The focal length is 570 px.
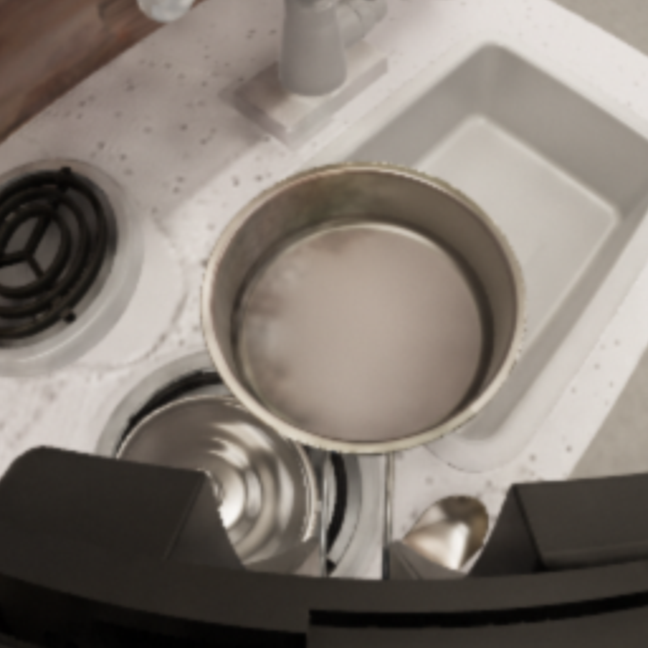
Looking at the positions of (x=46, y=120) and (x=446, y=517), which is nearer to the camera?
(x=446, y=517)

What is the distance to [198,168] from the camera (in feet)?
1.042

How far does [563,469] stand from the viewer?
0.814ft

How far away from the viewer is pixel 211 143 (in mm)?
325

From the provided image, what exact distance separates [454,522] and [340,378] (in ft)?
0.329

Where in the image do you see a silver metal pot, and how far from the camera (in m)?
(294, 297), 0.200 m

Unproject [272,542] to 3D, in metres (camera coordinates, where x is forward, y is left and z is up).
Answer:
(0.215, 0.021, -0.086)

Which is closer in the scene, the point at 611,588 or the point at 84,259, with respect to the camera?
the point at 611,588

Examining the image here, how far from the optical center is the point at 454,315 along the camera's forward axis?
194 millimetres

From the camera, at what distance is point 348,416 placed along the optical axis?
182 millimetres

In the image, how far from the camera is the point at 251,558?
21.2 cm

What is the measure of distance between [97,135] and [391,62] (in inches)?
7.81

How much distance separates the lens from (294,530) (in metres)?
0.220

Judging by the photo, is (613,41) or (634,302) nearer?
(634,302)

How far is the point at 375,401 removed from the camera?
0.183 metres

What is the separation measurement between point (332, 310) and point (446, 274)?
43mm

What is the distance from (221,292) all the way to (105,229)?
0.453 feet

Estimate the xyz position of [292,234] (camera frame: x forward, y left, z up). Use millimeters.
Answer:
(207, 12, 33)
